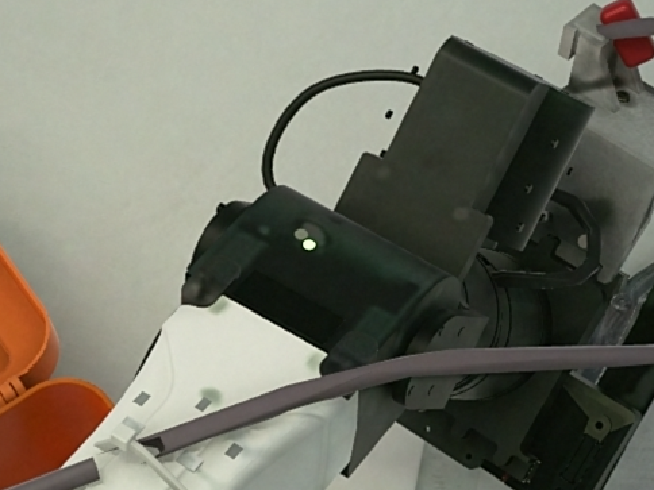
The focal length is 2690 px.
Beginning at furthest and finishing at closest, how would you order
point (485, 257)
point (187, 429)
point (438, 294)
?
point (485, 257)
point (438, 294)
point (187, 429)

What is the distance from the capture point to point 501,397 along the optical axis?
1.01m

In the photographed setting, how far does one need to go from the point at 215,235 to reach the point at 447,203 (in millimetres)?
81

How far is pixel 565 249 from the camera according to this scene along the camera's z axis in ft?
3.32

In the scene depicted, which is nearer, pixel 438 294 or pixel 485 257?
pixel 438 294

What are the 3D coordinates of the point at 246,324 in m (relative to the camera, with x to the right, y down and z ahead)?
(-0.025, 0.025, 0.834)

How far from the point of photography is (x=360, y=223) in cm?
90.8

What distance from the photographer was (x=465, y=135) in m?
0.90

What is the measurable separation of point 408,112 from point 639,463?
0.31 m

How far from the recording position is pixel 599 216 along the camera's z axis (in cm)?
100.2

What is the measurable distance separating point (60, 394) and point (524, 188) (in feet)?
0.81

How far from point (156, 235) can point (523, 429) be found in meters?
0.28

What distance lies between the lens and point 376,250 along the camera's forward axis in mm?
859

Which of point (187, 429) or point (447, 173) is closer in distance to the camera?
point (187, 429)

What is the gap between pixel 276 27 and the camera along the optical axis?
1271mm

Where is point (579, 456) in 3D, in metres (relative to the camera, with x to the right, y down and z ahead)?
(0.096, 0.081, 1.018)

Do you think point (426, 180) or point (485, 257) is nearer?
point (426, 180)

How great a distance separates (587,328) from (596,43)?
10.6 centimetres

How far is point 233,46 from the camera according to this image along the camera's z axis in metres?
1.27

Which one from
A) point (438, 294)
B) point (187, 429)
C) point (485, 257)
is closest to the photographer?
point (187, 429)

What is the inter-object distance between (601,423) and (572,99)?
160 millimetres

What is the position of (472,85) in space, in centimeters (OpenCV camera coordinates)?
(4.8, -5.3, 89.6)

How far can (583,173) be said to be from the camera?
100.1cm
